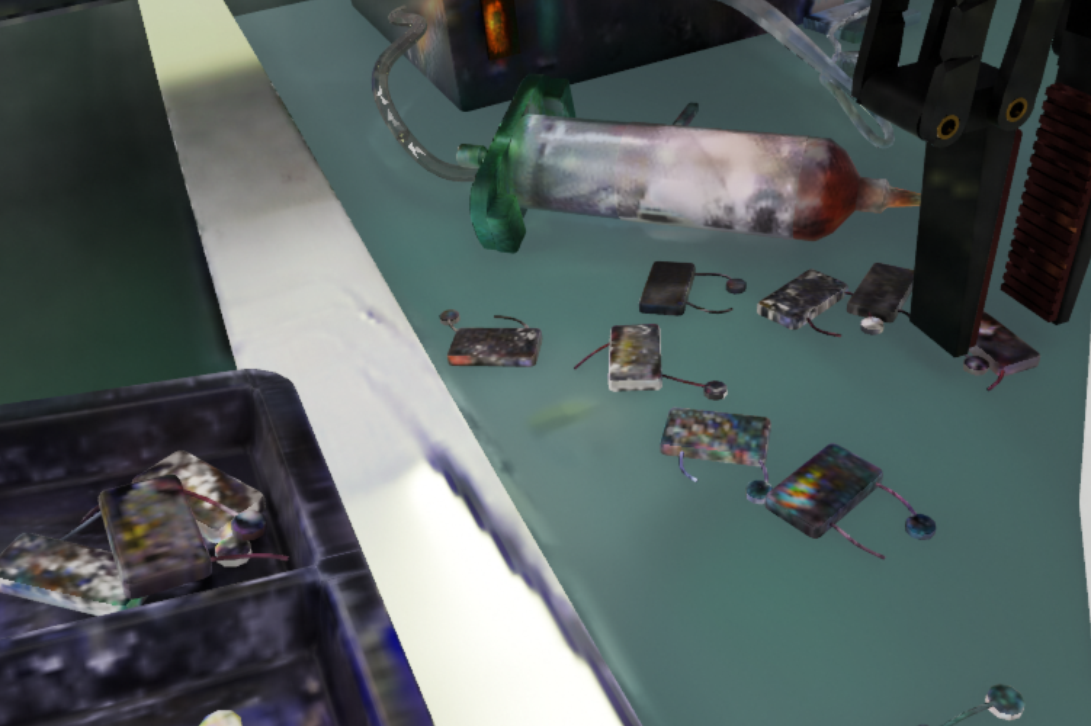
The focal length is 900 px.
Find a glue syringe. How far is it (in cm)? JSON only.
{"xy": [731, 177], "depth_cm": 33.7}
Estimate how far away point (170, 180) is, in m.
0.459
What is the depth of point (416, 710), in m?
0.153
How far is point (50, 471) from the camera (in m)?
0.209
